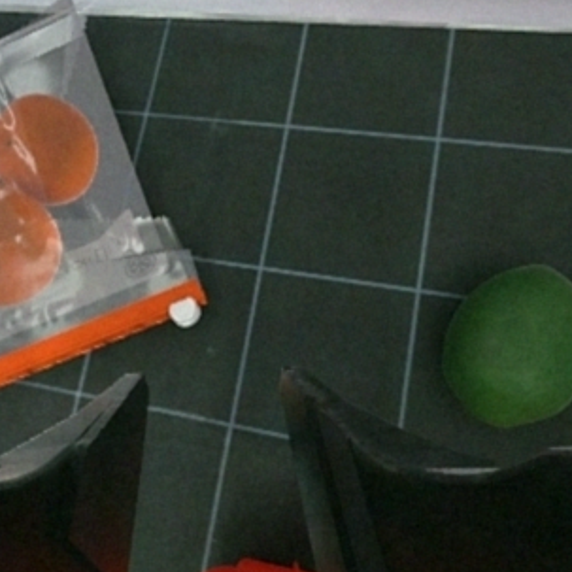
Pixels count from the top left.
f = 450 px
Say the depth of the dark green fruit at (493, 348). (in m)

0.24

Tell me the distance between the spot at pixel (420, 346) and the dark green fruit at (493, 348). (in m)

0.06

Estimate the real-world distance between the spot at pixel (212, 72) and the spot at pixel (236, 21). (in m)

0.05

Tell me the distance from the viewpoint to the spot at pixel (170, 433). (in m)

0.29

